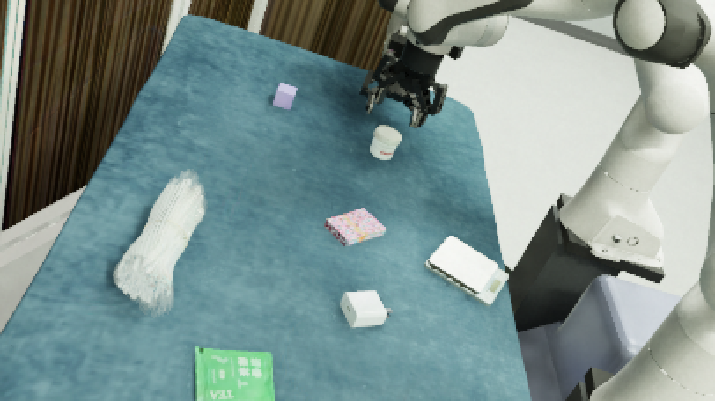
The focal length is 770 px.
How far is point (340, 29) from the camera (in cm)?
244.8
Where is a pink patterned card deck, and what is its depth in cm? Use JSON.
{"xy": [346, 227], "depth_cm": 128.5}
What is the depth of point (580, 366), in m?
1.367
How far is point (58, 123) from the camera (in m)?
1.766
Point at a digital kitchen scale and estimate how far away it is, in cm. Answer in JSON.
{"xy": [460, 264], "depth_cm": 130.4}
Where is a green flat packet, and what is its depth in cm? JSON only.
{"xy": [226, 380], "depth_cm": 96.5}
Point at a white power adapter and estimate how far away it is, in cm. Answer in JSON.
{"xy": [363, 315], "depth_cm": 111.2}
